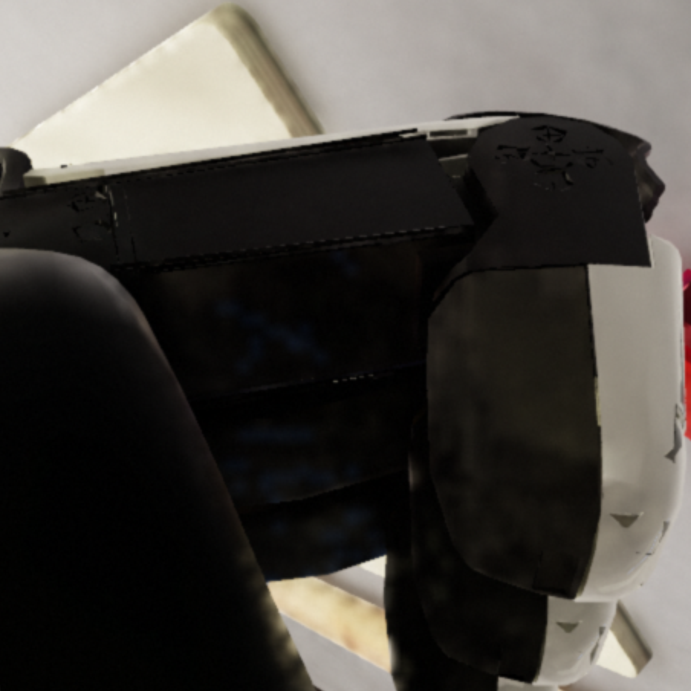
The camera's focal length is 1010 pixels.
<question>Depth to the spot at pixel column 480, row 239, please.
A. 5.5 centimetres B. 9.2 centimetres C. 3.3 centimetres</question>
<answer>B</answer>
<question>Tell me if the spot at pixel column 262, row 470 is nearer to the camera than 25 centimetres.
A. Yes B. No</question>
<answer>A</answer>
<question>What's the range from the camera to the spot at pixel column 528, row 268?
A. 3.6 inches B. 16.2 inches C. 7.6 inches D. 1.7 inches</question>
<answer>A</answer>
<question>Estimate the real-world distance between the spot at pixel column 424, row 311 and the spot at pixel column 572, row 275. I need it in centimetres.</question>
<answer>1.5 centimetres</answer>
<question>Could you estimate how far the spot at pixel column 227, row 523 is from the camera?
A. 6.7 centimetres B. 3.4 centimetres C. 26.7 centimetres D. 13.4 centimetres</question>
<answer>A</answer>
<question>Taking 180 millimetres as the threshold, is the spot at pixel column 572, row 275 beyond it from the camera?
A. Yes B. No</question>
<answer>B</answer>
